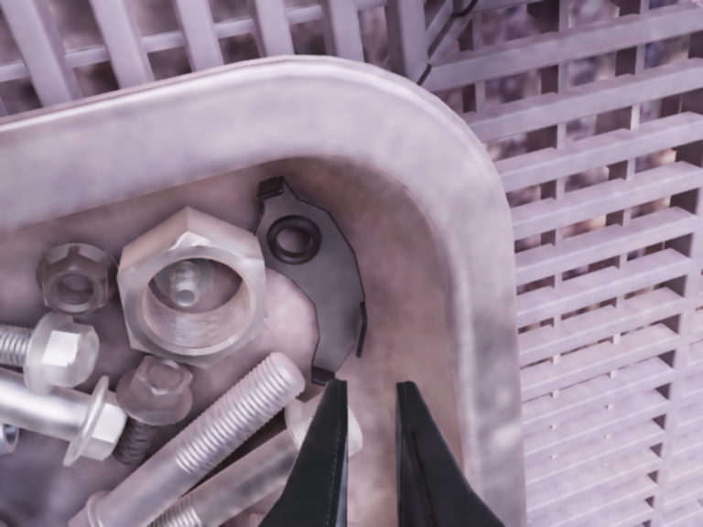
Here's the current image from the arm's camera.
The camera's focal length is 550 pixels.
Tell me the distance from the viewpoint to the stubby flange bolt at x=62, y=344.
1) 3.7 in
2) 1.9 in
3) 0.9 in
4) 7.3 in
1
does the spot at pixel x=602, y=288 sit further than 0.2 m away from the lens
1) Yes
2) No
2
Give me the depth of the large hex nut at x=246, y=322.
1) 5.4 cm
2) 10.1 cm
2
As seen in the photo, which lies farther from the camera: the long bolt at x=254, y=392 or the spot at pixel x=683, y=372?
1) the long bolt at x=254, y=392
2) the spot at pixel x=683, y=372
2
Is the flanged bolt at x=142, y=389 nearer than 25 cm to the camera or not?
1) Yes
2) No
1
